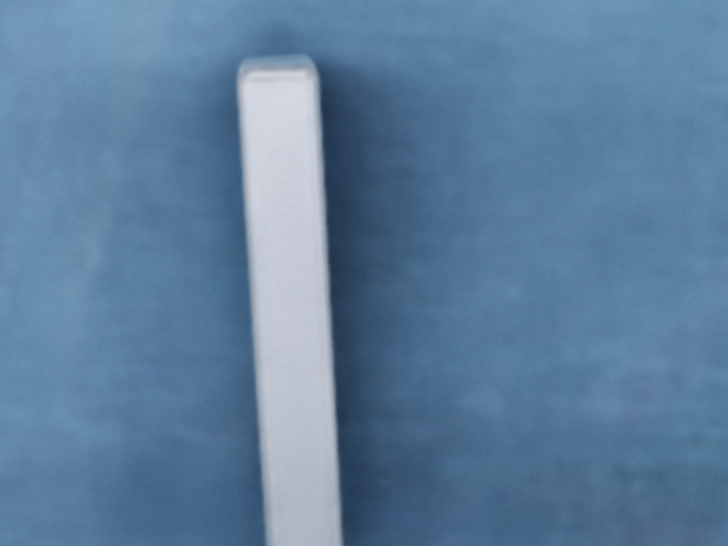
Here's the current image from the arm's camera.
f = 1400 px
how far is pixel 298,524 from the grey slab seen at 289,404 in real life
Answer in centimetres. Answer in JSON.
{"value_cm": 2.0}
what is distance of the grey slab seen at 289,404 to the camera
Answer in centimetres. Answer in JSON.
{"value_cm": 21.9}
Tell me the distance from the viewpoint to pixel 315,412. Answer in centimetres. Answer in JSON.
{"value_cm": 21.9}
How far away does pixel 266,71 sit from the point where this was shot? Answer in centimetres. Answer in JSON.
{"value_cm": 20.8}
Depth of pixel 304,289 from the viewer? Answer in centimetres. Answer in JSON.
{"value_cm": 21.5}
camera to pixel 317,230 distance pls
Answer in centimetres. Answer in JSON.
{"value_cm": 21.3}
